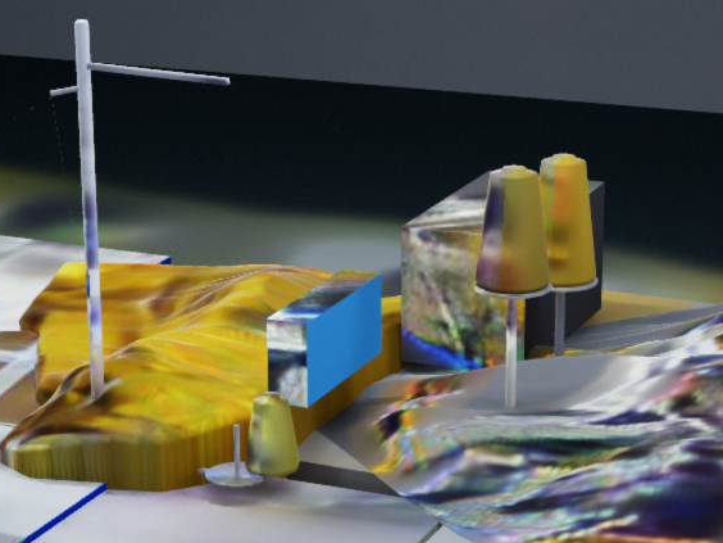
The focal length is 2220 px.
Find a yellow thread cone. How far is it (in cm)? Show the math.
Pixel: (540, 248)
Edges: (526, 168), (537, 291)
Span in the image = √((537 - 526)² + (291 - 168)²) = 123 px
Physical span ≈ 16.9 cm
Distance = focal length · physical span / span in the image = 2220 · 16.9 / 123 = 305.0 cm
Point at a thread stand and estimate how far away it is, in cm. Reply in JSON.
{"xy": [92, 239], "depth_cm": 303.7}
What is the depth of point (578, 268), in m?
3.233
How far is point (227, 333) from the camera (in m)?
3.328
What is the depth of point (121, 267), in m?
3.855
